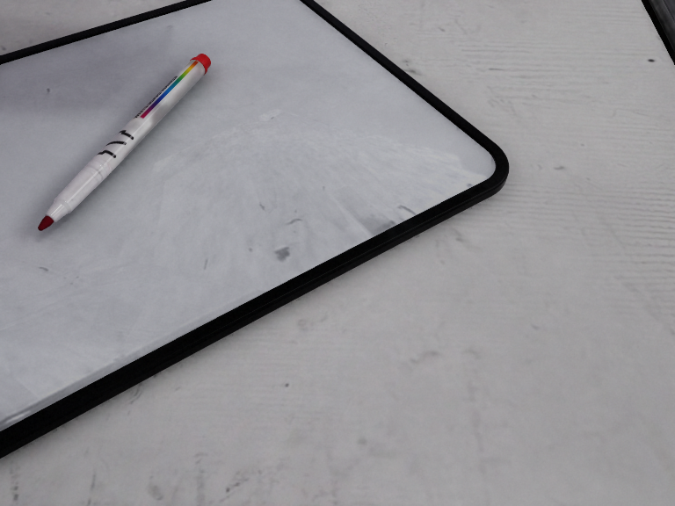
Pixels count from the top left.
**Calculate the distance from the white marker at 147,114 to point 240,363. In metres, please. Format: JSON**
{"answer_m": 0.132}

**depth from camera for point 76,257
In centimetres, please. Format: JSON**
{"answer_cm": 26.2}

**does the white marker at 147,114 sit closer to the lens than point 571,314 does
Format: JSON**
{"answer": false}

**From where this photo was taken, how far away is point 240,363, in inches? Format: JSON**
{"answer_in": 9.4}

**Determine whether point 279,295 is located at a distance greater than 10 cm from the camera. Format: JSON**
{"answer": true}

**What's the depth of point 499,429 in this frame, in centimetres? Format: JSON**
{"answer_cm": 22.7}

